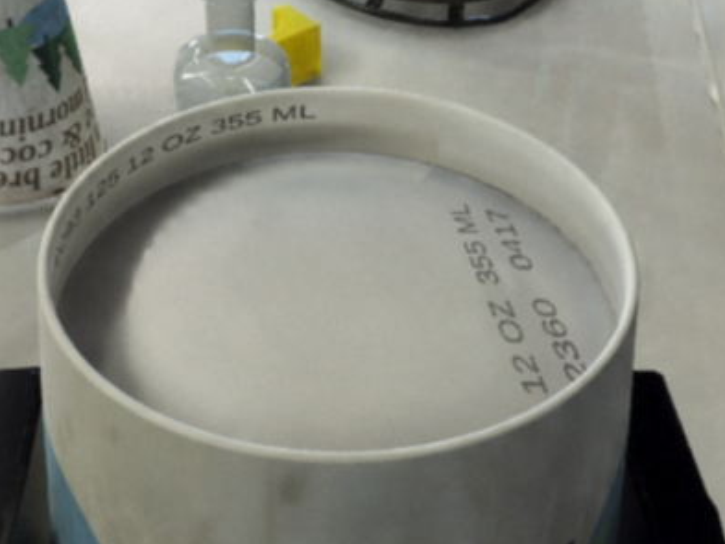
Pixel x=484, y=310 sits 12 centimeters from the camera.
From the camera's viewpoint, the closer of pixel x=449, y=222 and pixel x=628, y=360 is pixel x=628, y=360.
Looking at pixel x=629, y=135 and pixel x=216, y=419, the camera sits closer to pixel x=216, y=419.
